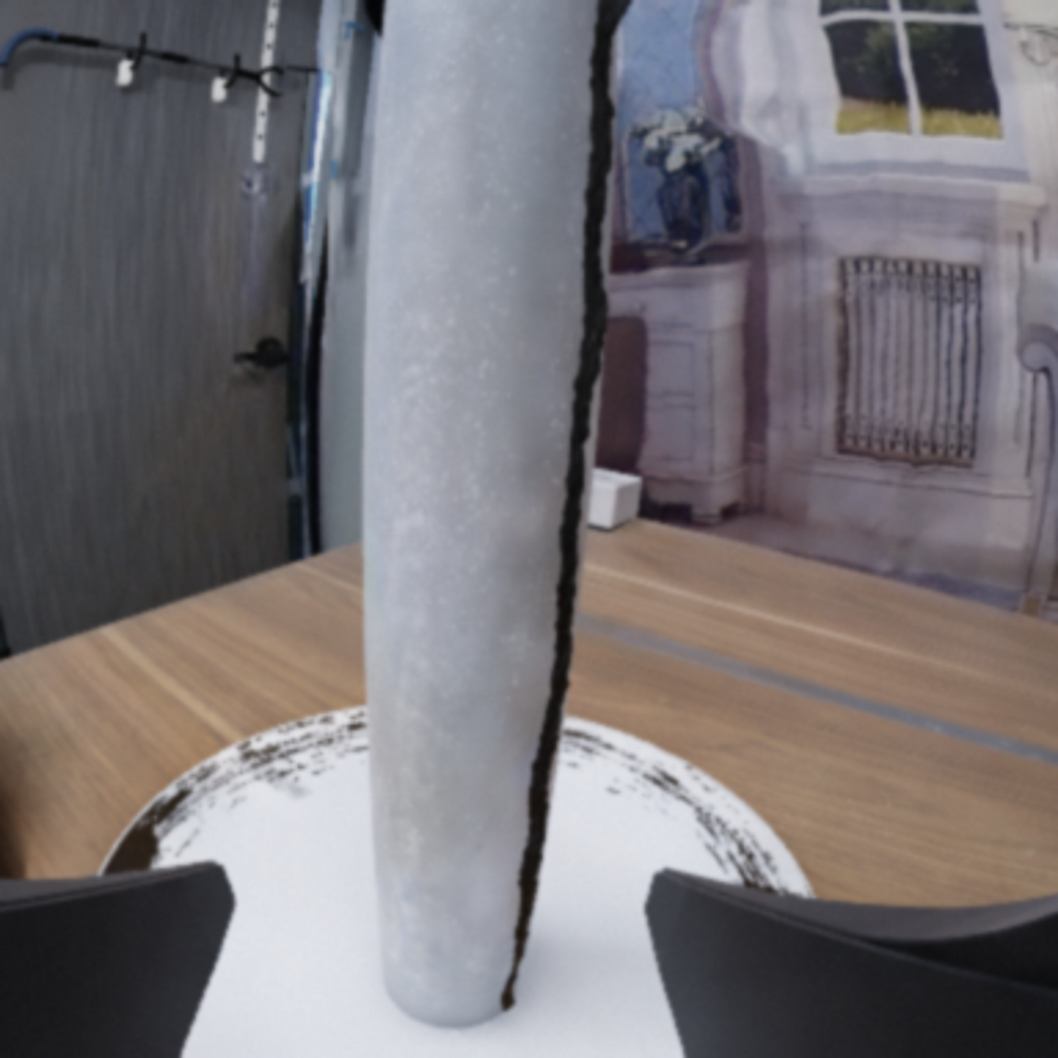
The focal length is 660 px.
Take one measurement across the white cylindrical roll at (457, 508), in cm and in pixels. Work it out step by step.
Physical size ≈ 4.2 cm
Opposite edges: (363, 501), (589, 519)
Apparent size = sqrt((589 - 363)^2 + (519 - 501)^2) = 227 px
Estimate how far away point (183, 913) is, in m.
0.081
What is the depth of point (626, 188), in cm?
64.4
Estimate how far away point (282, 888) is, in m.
0.213
